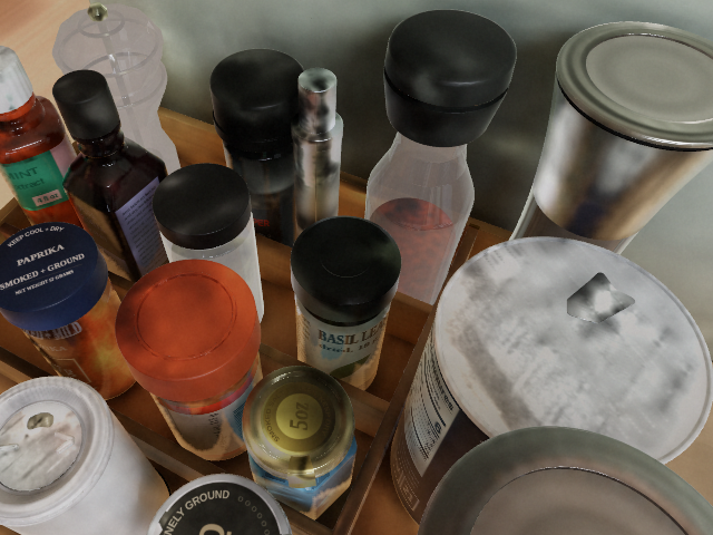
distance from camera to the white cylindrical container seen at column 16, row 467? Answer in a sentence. The distance from the camera to the white cylindrical container seen at column 16, row 467 comes out to 18.7cm.
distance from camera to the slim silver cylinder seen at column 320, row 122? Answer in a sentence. The distance from the camera to the slim silver cylinder seen at column 320, row 122 comes out to 25.7cm.
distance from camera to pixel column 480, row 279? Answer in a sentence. The distance from the camera to pixel column 480, row 279 comes out to 20.7cm.
